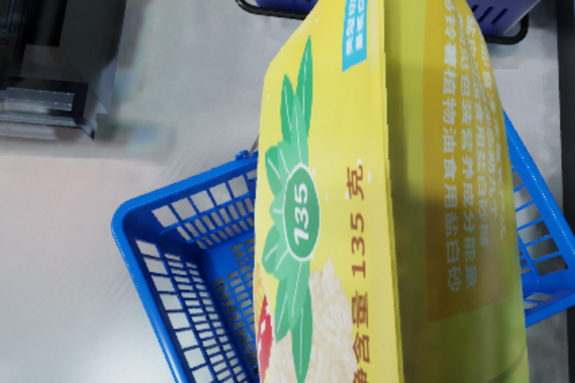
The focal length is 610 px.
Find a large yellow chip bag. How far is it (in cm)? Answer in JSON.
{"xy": [413, 149], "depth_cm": 10.8}
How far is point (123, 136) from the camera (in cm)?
77.8
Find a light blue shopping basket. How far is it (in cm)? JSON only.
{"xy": [129, 228], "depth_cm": 58.2}
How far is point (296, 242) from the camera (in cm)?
12.8
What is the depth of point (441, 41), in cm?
11.4
